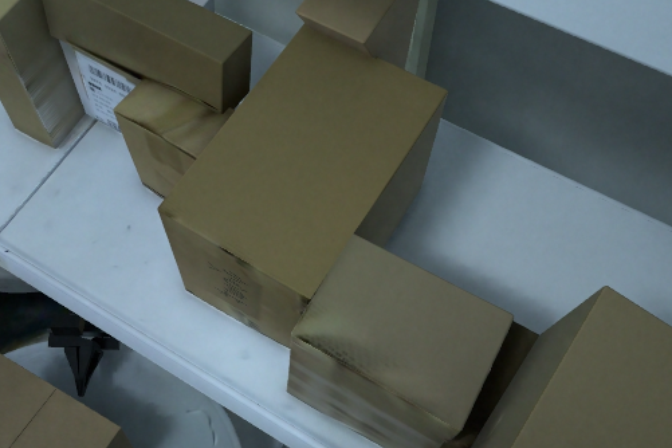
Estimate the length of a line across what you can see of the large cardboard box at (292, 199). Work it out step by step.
Actual span: about 29.3 cm
Edges: (209, 304), (398, 67)
Span in pixels = sqrt((398 - 209)^2 + (304 - 67)^2) = 303 px
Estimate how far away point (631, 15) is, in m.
0.243
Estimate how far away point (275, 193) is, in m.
0.653
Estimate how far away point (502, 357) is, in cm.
63.8
